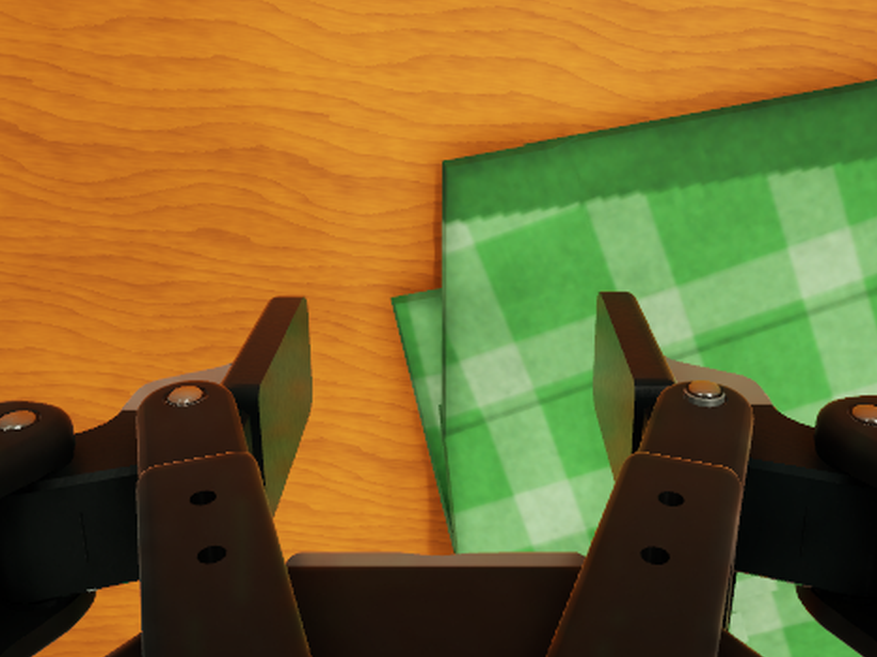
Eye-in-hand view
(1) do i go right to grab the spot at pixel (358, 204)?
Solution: No
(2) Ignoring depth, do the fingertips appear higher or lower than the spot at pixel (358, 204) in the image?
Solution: Lower
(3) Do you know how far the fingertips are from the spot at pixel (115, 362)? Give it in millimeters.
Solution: 109mm
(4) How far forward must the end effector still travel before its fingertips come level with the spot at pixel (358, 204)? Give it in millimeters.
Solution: 54mm
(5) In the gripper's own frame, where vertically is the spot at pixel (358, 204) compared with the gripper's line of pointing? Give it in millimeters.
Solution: 11mm up
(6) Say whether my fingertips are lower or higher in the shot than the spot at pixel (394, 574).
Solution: Higher
